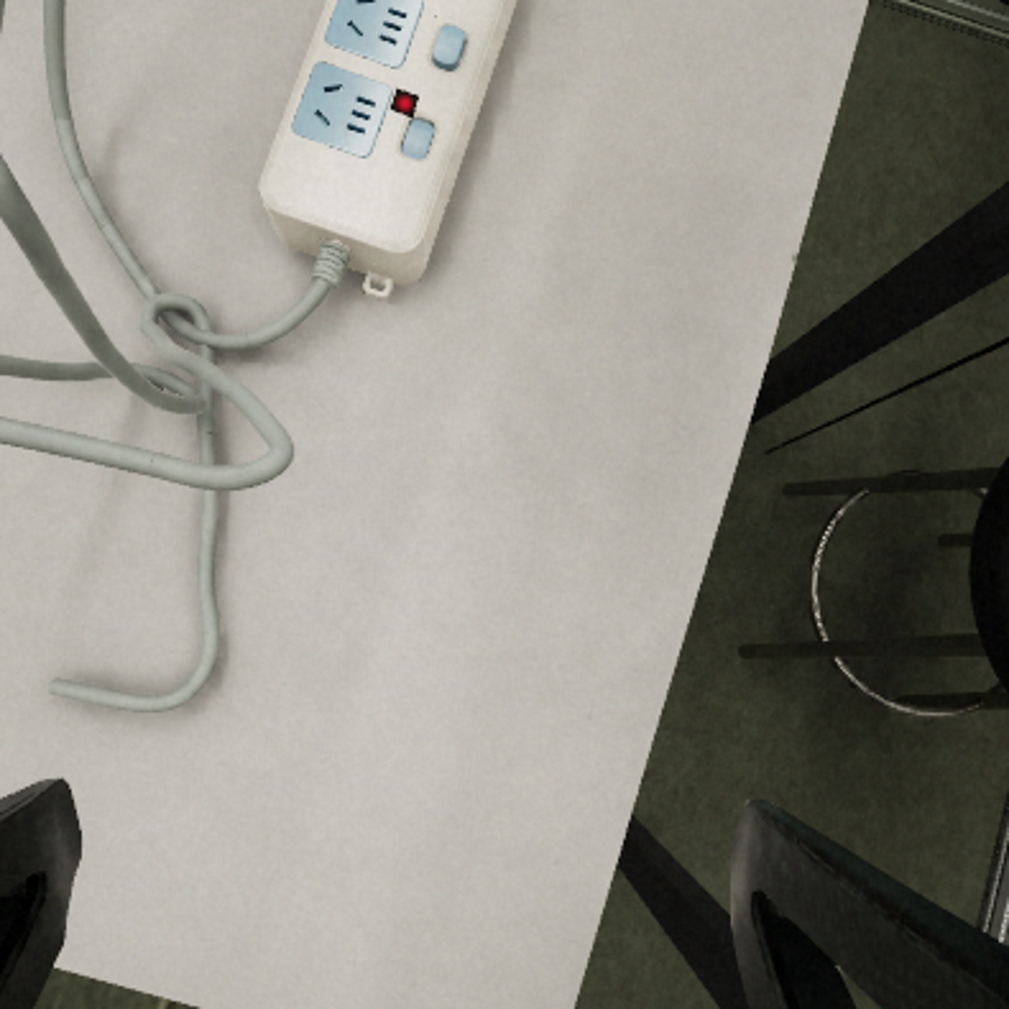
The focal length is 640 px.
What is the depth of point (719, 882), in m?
0.921
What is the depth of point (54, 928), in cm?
8.5
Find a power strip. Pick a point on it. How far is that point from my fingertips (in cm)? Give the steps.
Where the fingertips would meet: pixel (407, 833), depth ~ 9.3 cm
Power strip: pixel (356, 103), depth ~ 26.5 cm
Forward = object depth - fingertip depth = 26.5 - 9.3 = 17.2 cm
Right of the fingertips ~ -3.9 cm
Down from the fingertips ~ -23.1 cm
Total distance = sqrt(forward**2 + right**2 + down**2) = sqrt(17.2**2 + (-3.9)**2 + (-23.1)**2) = 29.1 cm
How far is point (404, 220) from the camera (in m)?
0.264
